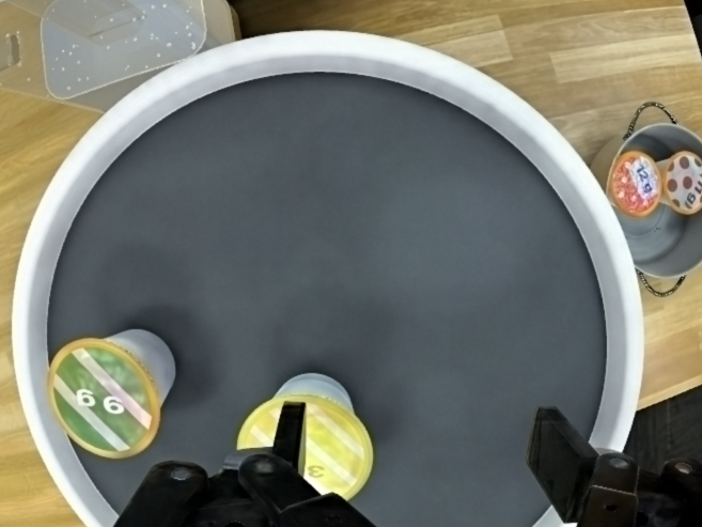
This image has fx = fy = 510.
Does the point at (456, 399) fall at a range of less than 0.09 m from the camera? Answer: no
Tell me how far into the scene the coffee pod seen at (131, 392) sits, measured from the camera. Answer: 0.175 m
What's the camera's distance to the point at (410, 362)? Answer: 0.217 m
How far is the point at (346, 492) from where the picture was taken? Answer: 0.180 m
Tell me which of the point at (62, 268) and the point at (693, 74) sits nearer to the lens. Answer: the point at (62, 268)
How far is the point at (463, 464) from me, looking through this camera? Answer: 0.224 m
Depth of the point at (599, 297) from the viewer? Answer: 0.213 m
